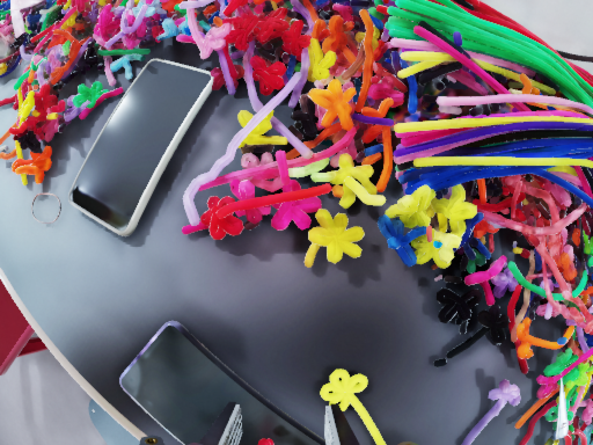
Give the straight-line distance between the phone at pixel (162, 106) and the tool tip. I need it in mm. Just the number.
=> 262
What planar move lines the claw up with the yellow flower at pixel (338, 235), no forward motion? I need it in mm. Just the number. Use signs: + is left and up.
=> (-37, 116)
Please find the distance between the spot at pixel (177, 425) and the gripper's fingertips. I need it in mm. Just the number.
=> 100
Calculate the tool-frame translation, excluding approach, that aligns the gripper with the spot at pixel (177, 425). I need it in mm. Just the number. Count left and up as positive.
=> (86, -36)
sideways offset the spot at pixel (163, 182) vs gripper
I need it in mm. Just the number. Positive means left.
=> 103
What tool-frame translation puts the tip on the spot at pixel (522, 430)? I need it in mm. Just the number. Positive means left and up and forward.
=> (-241, -89, 52)
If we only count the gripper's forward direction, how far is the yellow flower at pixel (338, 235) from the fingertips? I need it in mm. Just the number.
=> 36
